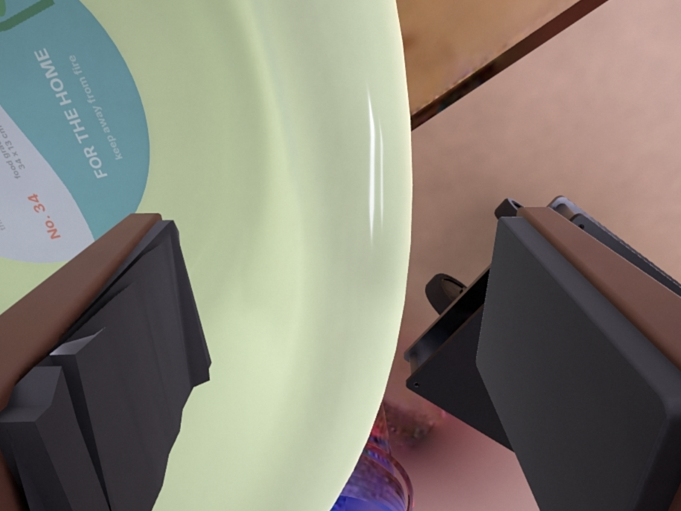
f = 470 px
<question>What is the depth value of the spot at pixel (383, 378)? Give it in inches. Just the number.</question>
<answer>3.6</answer>
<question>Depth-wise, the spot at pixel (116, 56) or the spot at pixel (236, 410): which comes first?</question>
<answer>spot at pixel (236, 410)</answer>
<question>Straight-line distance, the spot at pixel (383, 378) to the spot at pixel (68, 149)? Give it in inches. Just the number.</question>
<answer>7.5</answer>
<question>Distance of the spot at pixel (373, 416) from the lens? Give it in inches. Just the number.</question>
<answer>3.8</answer>
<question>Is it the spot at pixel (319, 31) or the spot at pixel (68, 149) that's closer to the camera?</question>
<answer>spot at pixel (319, 31)</answer>
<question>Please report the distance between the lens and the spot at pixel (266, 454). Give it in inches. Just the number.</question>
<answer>4.4</answer>
